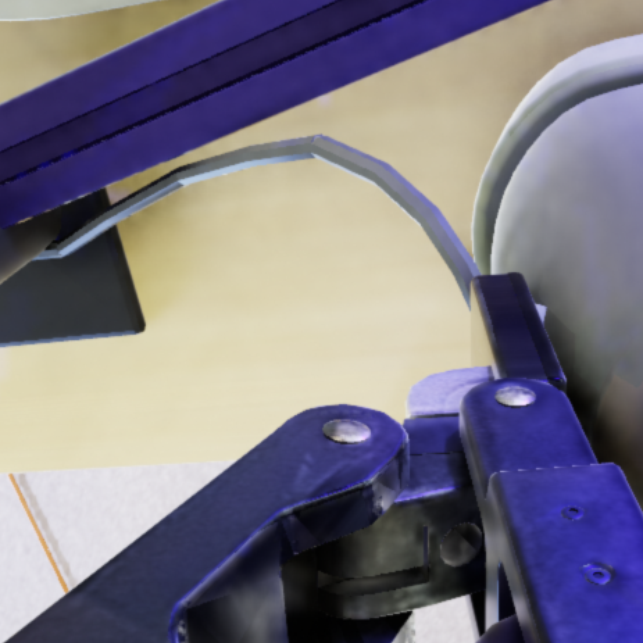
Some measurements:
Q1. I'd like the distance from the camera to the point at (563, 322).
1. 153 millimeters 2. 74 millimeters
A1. 1

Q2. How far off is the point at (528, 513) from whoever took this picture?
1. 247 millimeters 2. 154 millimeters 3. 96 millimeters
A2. 3

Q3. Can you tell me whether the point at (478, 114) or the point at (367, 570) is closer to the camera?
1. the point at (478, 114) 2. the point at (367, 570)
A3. 2

